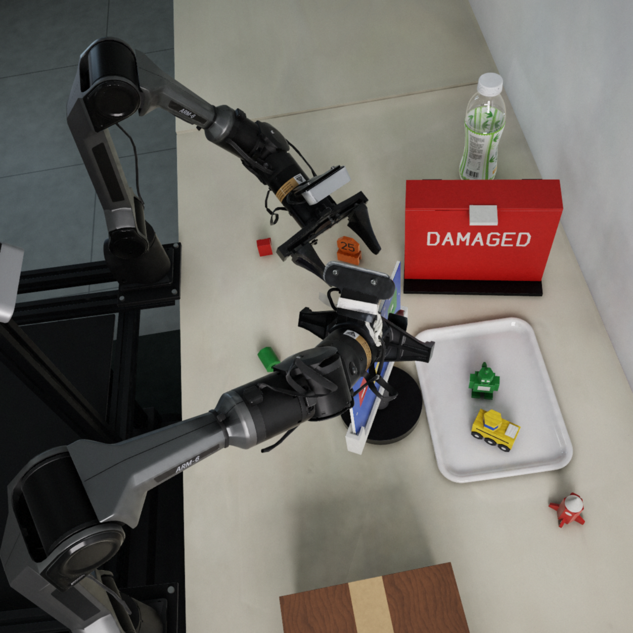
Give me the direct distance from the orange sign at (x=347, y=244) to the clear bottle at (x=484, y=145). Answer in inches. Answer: 11.7 inches
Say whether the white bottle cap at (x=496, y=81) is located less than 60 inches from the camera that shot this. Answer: Yes
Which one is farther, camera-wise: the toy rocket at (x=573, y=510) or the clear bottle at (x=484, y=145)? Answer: The clear bottle
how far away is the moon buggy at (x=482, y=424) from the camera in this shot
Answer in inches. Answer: 38.8 inches
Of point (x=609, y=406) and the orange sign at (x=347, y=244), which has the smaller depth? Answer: Point (x=609, y=406)
